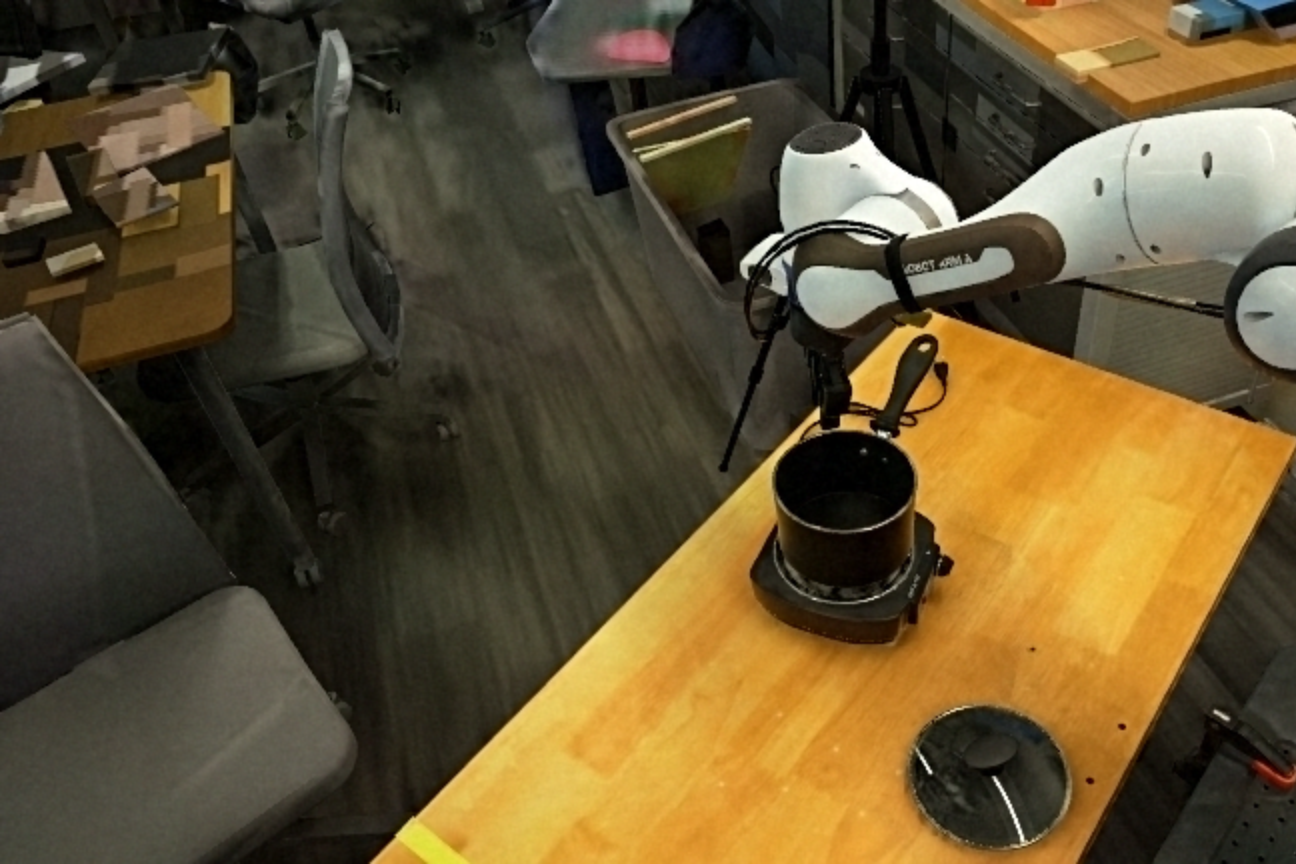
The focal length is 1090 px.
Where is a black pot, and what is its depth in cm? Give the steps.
Position in the image: (833, 501)
Endpoints: (788, 448), (913, 465)
Size in the image = sqrt((913 - 788)**2 + (465 - 448)**2) = 126 px
Physical size ~ 14.7 cm
Depth = focal length * physical size / size in the image = 1090 * 14.7 / 126 = 127.2 cm
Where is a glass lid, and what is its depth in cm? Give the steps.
Position in the image: (985, 763)
Endpoints: (908, 778), (1070, 778)
Size in the image = 1070 - 908 = 162 px
Physical size ~ 16.7 cm
Depth = focal length * physical size / size in the image = 1090 * 16.7 / 162 = 112.4 cm
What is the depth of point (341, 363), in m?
2.309
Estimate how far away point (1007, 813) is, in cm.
109.4
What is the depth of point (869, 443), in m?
1.293
